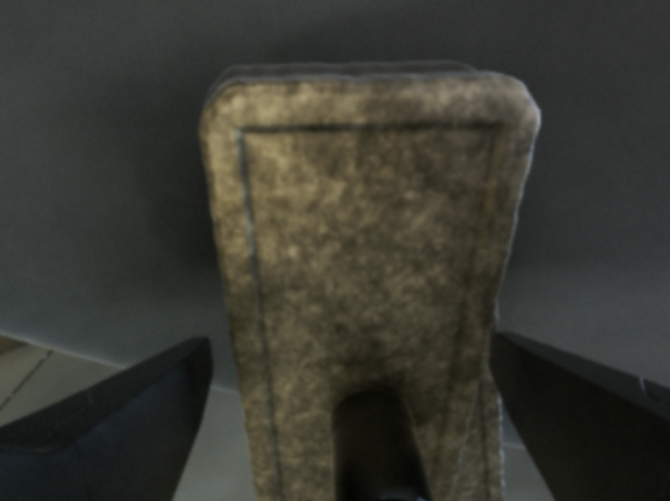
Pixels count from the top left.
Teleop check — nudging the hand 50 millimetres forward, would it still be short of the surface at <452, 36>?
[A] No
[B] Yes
A
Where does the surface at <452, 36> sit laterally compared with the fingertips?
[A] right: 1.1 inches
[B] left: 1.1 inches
A
